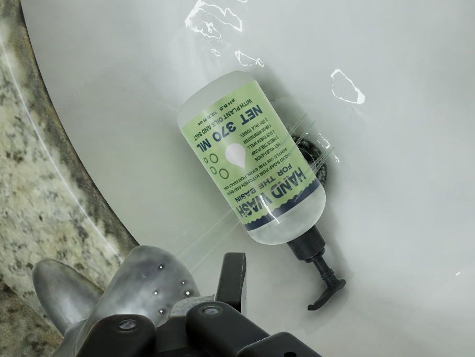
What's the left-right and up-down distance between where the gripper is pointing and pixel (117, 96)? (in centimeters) left: 14.4; up: 3.9
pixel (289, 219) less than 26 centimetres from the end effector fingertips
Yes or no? Yes.
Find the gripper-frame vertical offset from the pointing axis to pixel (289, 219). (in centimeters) down: 4.2
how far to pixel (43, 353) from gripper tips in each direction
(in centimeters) left: 19.2; down: 13.2; forward: 14.2
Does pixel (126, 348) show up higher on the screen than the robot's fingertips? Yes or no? No.
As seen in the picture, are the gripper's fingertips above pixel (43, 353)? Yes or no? Yes.
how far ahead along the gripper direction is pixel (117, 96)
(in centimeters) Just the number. 22.4
